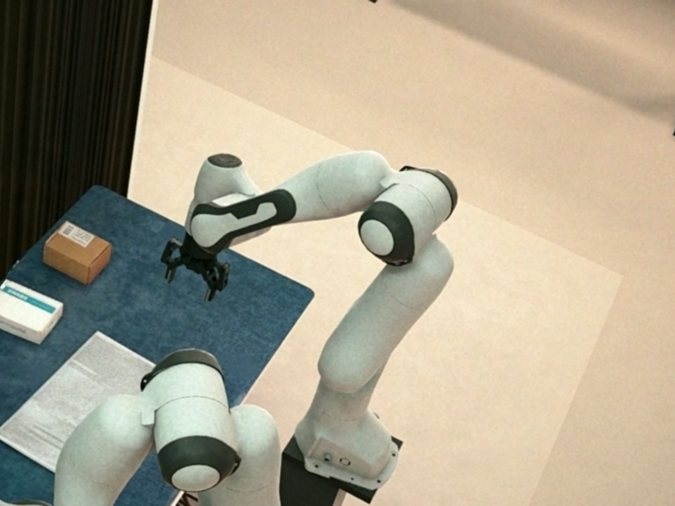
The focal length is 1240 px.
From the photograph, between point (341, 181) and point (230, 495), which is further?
point (341, 181)

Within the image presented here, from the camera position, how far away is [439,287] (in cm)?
219.8

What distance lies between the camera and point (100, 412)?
1.765 metres

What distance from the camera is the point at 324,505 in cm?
264.7

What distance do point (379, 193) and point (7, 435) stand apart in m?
0.917

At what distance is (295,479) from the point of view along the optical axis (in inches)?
103.86

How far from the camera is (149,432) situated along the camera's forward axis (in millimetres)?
1774

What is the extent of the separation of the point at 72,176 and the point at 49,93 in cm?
31.9

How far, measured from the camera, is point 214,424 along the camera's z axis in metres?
1.746

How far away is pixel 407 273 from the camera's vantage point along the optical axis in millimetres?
2183

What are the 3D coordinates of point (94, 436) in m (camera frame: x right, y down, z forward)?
(-0.345, 0.261, 1.760)

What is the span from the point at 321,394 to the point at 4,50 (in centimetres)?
97.6

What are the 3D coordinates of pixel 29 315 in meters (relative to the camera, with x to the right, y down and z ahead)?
(-0.661, 0.134, 2.656)

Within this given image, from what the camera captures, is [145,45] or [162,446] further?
[145,45]

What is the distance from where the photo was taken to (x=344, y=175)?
2175 millimetres

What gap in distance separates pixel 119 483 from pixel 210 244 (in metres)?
0.643

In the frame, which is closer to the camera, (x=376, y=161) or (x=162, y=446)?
(x=162, y=446)
